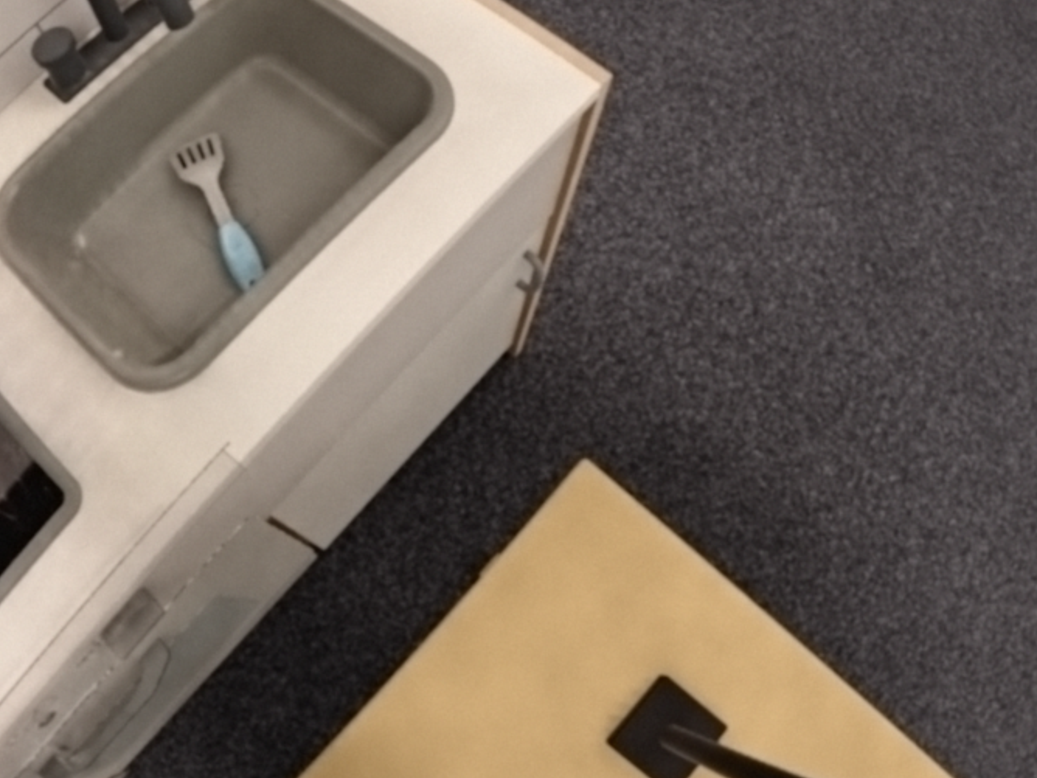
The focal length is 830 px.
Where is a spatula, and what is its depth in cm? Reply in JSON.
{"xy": [246, 253], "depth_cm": 47.5}
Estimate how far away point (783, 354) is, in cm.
97.8
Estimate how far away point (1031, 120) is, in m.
1.098
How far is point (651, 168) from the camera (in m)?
1.040
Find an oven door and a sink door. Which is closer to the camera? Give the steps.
Oven door: at (190, 640), depth: about 62.3 cm
Sink door: at (360, 472), depth: about 73.6 cm
Depths: 62.3 < 73.6
Closer: oven door
